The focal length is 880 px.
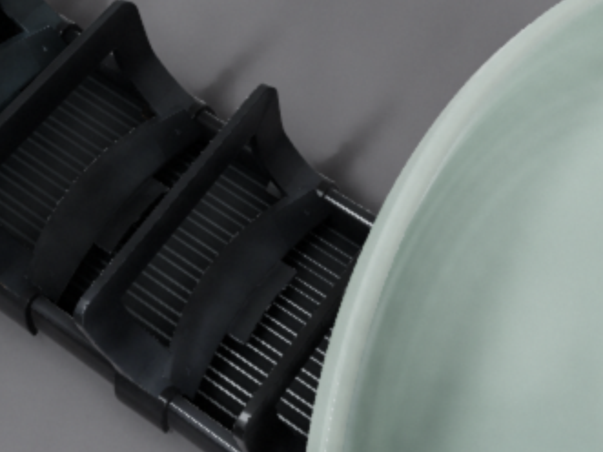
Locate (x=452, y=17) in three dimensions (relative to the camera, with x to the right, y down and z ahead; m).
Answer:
(0.071, -0.098, 0.413)

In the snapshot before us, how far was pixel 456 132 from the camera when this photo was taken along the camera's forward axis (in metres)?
0.124

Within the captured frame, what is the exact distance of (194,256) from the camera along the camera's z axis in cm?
35.9

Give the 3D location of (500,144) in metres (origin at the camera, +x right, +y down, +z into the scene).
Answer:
(0.035, -0.014, 0.156)

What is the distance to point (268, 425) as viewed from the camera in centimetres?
27.8

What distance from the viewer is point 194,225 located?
0.365m

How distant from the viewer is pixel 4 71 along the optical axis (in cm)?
38.0

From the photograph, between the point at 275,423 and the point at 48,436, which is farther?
the point at 48,436

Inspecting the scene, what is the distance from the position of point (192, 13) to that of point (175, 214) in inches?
6.19

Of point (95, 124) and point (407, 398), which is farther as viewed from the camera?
point (95, 124)

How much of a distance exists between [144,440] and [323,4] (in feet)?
0.707

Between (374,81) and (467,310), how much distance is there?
25.7 centimetres

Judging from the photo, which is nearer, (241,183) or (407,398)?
(407,398)

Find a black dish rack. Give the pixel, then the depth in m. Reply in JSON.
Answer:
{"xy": [141, 190], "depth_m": 0.363}

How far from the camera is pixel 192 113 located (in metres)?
0.367

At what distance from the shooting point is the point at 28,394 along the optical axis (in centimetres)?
34.2

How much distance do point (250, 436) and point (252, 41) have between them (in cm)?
20.8

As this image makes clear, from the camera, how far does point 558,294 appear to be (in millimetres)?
165
